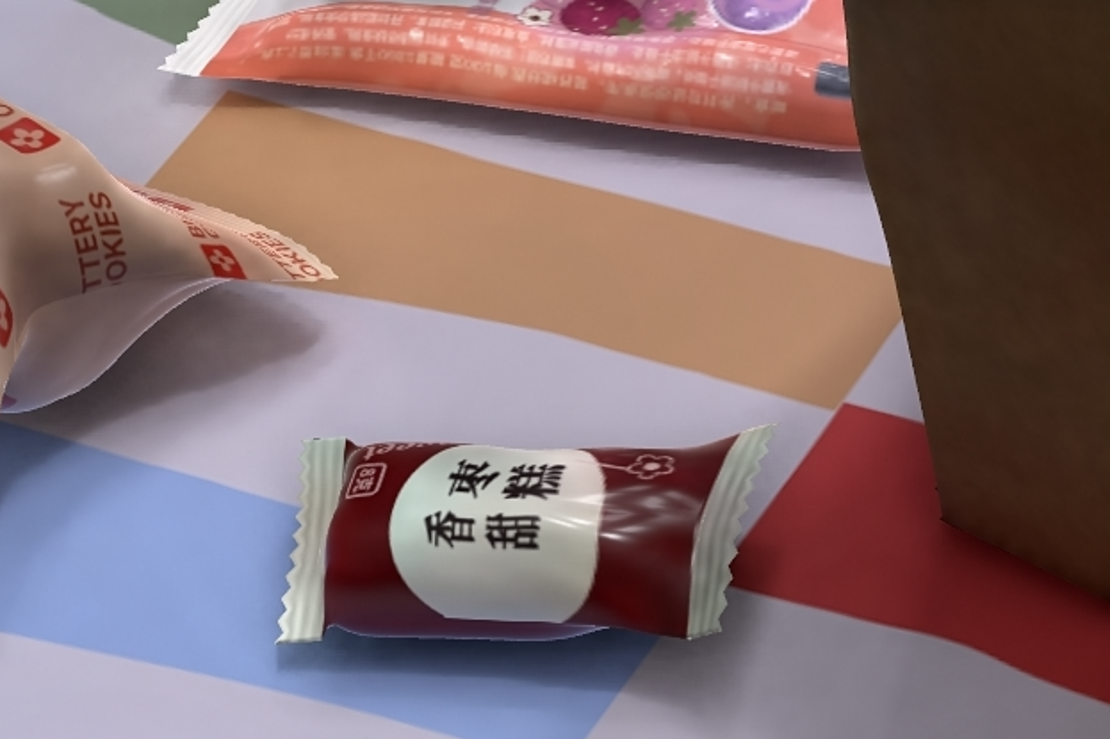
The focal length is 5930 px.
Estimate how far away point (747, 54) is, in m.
0.785
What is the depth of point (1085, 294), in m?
0.673
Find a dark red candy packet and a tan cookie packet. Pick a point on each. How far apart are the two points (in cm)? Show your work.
Dark red candy packet: at (558, 540), depth ≈ 71.2 cm
Tan cookie packet: at (24, 316), depth ≈ 74.9 cm
Offset across the image ≈ 7.1 cm
Depth offset = 74.9 − 71.2 = 3.7 cm
Total distance = √(offset across the image² + depth offset²) = √(7.1² + 3.7²) = 8.0 cm
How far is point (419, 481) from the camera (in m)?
0.723
